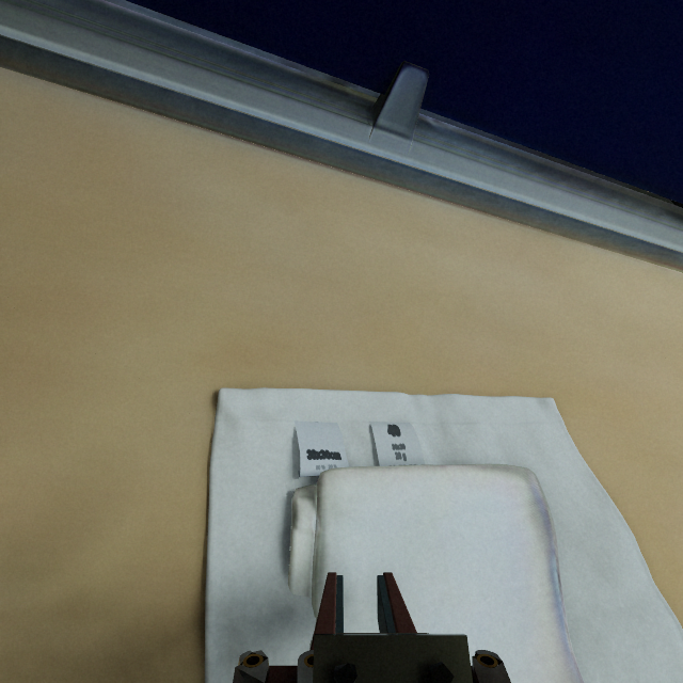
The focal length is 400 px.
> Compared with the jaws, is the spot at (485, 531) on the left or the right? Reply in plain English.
right
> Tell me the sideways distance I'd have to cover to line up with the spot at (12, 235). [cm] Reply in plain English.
About 25.0 centimetres to the left.
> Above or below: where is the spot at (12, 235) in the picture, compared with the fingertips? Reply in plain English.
In the picture, the spot at (12, 235) is above the fingertips.
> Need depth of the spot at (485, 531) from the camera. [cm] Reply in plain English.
24.7 centimetres from the camera.
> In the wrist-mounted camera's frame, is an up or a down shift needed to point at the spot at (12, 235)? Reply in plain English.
Go up.
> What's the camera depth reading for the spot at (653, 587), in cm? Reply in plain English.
That's 28.3 centimetres.
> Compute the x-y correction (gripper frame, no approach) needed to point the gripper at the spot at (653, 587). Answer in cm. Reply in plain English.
It's 20.9 centimetres to the right and 4.4 centimetres down in the gripper's frame.
